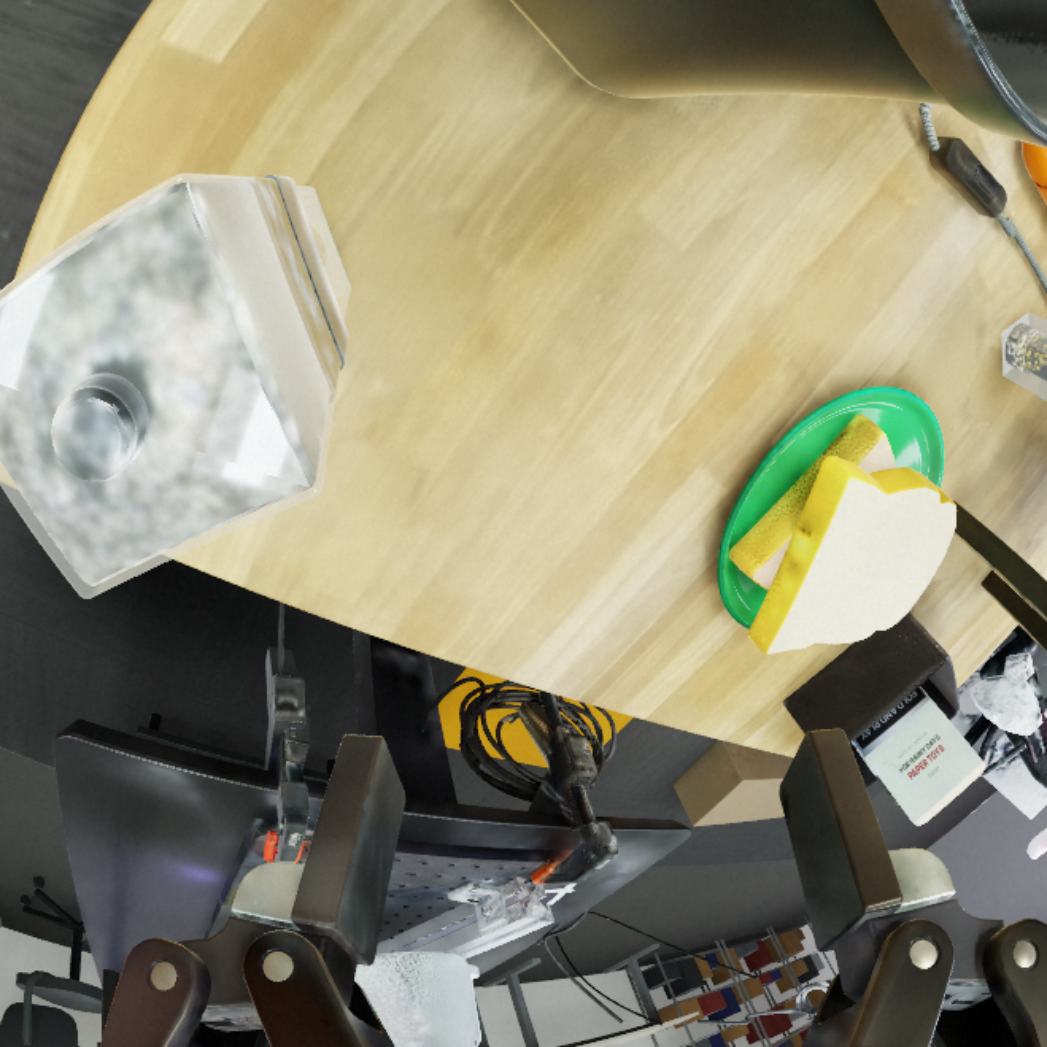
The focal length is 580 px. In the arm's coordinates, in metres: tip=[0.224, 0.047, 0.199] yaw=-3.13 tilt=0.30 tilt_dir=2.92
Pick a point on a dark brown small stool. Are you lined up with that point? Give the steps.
Dark brown small stool: pixel (1044, 609)
Going straight down, the gripper lands at: (466, 416)
Gap right in the picture ≈ 0.340 m
Gap up in the picture ≈ -0.107 m
Picture right, in the arm's axes = (cos(yaw), sin(yaw)) = (cos(-3.13), sin(-3.13)) = (-1.000, -0.012)
Picture up, in the arm's axes = (-sin(yaw), cos(yaw)) = (0.012, -1.000)
Move = gap right × picture right + gap up × picture up = 0.340 × (-1.000, -0.012) + (-0.107) × (0.012, -1.000) = (-0.341, 0.103) m
Target = tip + move = (0.224, 0.047) + (-0.341, 0.103) = (-0.117, 0.150) m
Length of the move = √((-0.341)² + 0.103²) = 0.356 m
Lined up (within 0.02 m)? 0.356 ≥ 0.02, so no
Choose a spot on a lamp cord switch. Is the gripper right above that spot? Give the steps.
Lamp cord switch: pixel (990, 197)
Going straight down, the gripper lands at: (466, 416)
Gap right in the picture ≈ 0.271 m
Gap up in the picture ≈ 0.122 m
Picture right, in the arm's axes = (cos(yaw), sin(yaw)) = (cos(-3.13), sin(-3.13)) = (-1.000, -0.012)
Picture up, in the arm's axes = (-sin(yaw), cos(yaw)) = (0.012, -1.000)
Move = gap right × picture right + gap up × picture up = 0.271 × (-1.000, -0.012) + 0.122 × (0.012, -1.000) = (-0.270, -0.125) m
Target = tip + move = (0.224, 0.047) + (-0.270, -0.125) = (-0.046, -0.078) m
Length of the move = √((-0.270)² + (-0.125)²) = 0.298 m
Lined up (within 0.02 m)? 0.298 ≥ 0.02, so no
